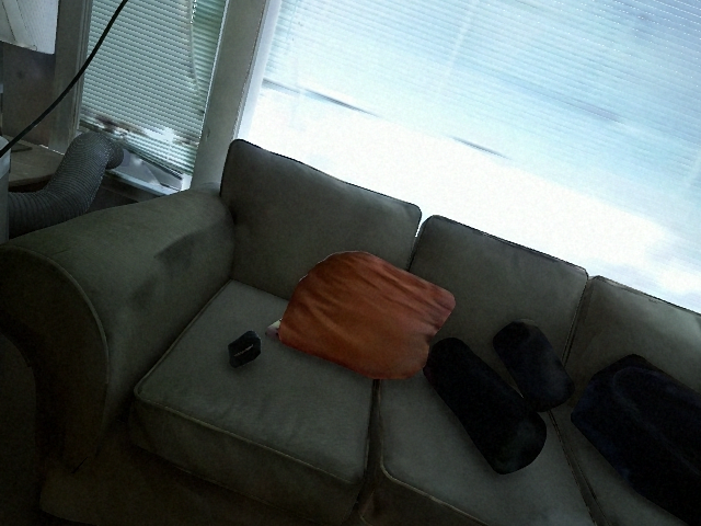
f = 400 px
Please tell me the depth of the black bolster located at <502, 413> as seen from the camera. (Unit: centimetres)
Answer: 91.8 cm
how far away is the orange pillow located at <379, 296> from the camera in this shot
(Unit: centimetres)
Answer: 116.4 cm
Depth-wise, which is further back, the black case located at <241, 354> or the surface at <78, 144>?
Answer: The surface at <78, 144>
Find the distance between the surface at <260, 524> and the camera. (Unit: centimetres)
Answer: 91.3 cm
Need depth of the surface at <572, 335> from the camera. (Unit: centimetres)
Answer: 136.5 cm
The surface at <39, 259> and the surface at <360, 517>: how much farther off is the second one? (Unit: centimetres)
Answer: 13.3 cm
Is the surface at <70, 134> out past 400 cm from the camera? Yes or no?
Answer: No
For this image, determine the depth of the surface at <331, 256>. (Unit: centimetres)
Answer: 122.0 cm
